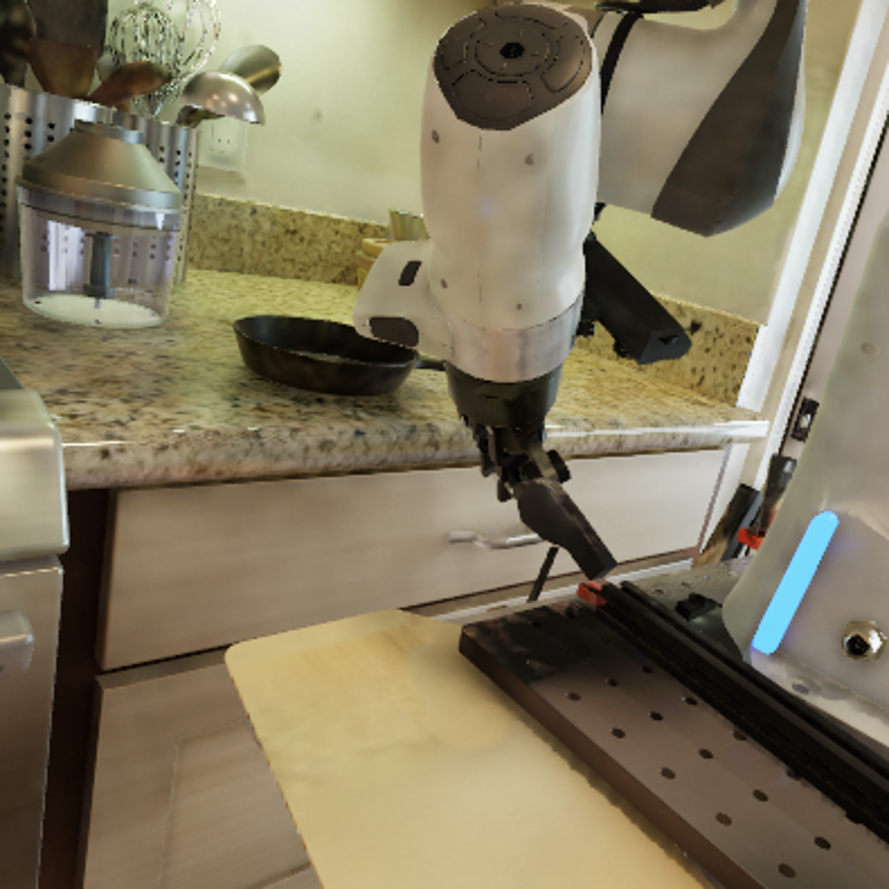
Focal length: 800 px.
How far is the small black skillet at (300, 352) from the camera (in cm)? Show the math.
Real size ≈ 13.9 cm
Edge pixels: (238, 342), (411, 371)
Size in pixels = √((411 - 238)² + (371 - 342)²) = 175 px
Depth = focal length × real size / size in pixels = 800 × 13.9 / 175 = 63.5 cm
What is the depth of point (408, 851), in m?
0.26
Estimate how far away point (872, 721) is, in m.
0.34
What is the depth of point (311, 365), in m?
0.61
